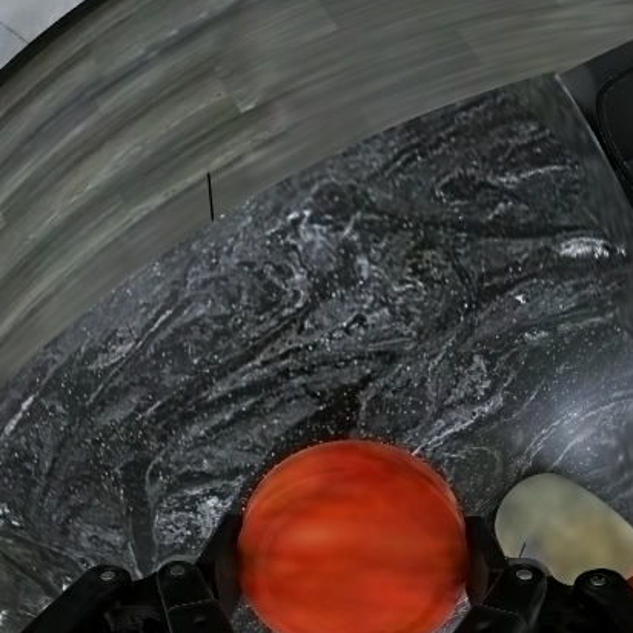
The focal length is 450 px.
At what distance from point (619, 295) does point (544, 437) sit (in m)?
0.12

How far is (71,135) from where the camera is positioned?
1.34 m

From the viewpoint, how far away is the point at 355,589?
0.12m

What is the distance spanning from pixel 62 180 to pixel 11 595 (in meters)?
1.39

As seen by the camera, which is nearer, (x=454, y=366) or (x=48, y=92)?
(x=454, y=366)

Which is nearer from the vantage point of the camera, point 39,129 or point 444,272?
point 444,272

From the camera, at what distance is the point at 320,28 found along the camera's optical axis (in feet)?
4.17

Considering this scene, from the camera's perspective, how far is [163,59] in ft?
4.30

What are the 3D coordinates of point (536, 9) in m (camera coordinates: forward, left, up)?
(1.210, -0.704, 1.134)

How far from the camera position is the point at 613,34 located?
118.5 cm

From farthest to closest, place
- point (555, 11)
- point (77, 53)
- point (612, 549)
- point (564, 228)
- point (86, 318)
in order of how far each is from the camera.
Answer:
point (77, 53) → point (555, 11) → point (86, 318) → point (564, 228) → point (612, 549)

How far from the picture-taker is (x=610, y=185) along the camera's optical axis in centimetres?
26.5

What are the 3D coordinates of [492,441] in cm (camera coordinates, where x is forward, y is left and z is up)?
(27.1, -11.6, -8.0)

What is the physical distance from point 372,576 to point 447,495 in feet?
0.11

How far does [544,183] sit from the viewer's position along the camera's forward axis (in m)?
0.27

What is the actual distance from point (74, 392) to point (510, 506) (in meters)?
0.32

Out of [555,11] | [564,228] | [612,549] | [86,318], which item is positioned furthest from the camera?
[555,11]

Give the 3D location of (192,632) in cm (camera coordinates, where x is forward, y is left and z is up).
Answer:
(6.6, 2.5, -5.6)

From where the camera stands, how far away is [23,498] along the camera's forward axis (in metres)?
0.30

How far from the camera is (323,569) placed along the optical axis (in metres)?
0.12

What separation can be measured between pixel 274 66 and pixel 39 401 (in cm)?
129.8

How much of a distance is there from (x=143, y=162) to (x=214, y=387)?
49.46 inches

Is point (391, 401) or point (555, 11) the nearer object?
point (391, 401)
